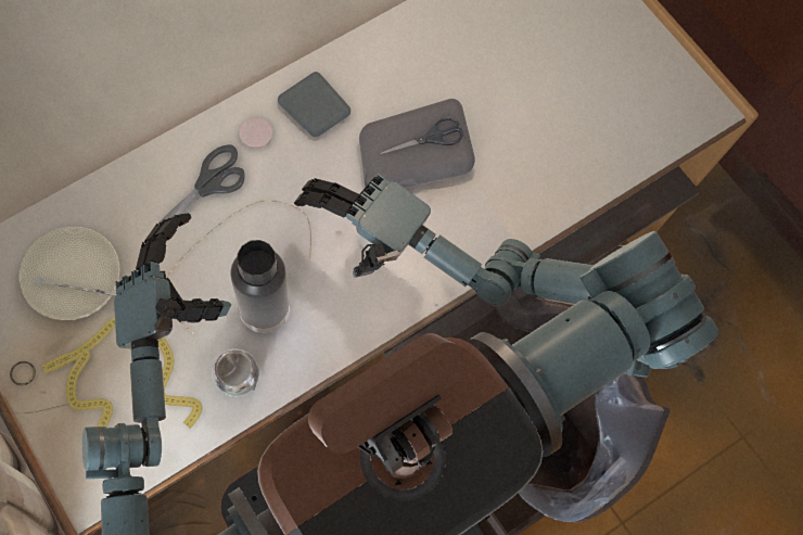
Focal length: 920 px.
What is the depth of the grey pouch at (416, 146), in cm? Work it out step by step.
Physical span ≈ 21.5 cm
Opposite edges: (361, 159), (468, 134)
Apparent span = √((468 − 361)² + (159 − 134)²) = 110 px
Depth = focal length × physical span ÷ apparent span = 920 × 21.5 ÷ 110 = 179.8 cm
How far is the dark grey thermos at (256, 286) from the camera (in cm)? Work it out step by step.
Physical span ≈ 9.1 cm
Opposite edges: (234, 292), (286, 279)
Apparent span = √((286 − 234)² + (292 − 279)²) = 54 px
Depth = focal length × physical span ÷ apparent span = 920 × 9.1 ÷ 54 = 155.0 cm
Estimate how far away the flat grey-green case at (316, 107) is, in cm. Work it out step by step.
Physical span ≈ 12.0 cm
Opposite edges: (295, 83), (333, 126)
Apparent span = √((333 − 295)² + (126 − 83)²) = 57 px
Depth = focal length × physical span ÷ apparent span = 920 × 12.0 ÷ 57 = 193.7 cm
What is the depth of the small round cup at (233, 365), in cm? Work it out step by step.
Physical span ≈ 8.3 cm
Opposite edges: (228, 350), (242, 394)
Apparent span = √((242 − 228)² + (394 − 350)²) = 46 px
Depth = focal length × physical span ÷ apparent span = 920 × 8.3 ÷ 46 = 166.0 cm
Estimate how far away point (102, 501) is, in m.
1.308
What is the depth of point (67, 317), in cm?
169.6
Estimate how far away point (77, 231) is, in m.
1.746
